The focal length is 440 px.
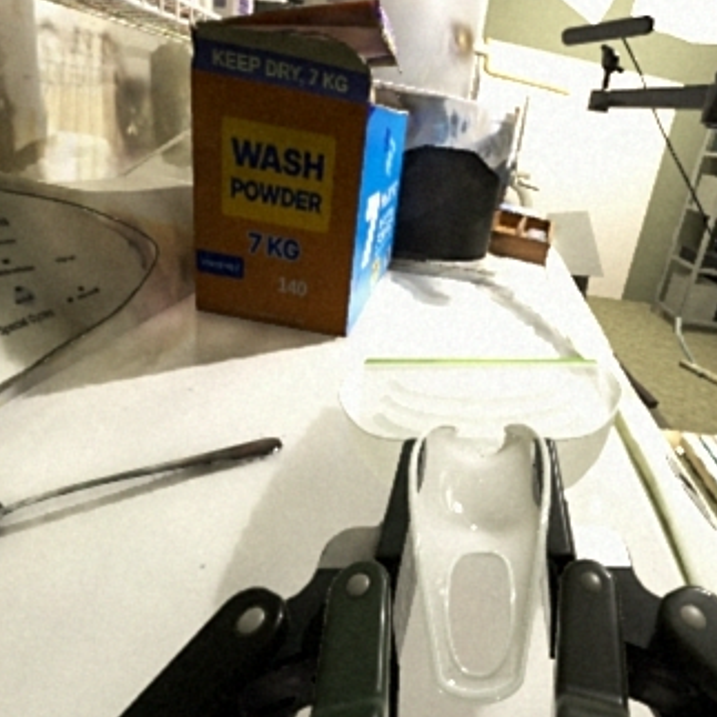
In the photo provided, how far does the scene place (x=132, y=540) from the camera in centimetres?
29.7

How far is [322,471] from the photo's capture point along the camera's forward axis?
0.33 meters

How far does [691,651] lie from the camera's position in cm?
7.4

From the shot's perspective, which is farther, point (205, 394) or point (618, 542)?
point (205, 394)

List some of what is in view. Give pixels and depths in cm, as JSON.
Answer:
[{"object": "dark bin", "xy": [436, 156], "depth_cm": 62.7}, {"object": "clear dust pan", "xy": [502, 394], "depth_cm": 32.0}]

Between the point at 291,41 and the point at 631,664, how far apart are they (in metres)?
0.44

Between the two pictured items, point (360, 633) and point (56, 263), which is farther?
point (56, 263)

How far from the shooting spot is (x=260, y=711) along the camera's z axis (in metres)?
0.11

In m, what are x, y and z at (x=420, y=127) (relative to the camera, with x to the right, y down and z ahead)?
(0.103, -0.360, 0.603)

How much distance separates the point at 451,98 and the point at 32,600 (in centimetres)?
63.3

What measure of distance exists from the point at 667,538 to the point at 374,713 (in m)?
0.33

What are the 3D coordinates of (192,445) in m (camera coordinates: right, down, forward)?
(-0.091, 0.044, 0.357)

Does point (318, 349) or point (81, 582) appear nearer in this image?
point (81, 582)

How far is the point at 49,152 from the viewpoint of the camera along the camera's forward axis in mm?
825

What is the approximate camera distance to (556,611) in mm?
92

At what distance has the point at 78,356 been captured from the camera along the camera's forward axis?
445 millimetres

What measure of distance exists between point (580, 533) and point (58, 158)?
3.216 feet

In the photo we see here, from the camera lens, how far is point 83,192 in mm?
453
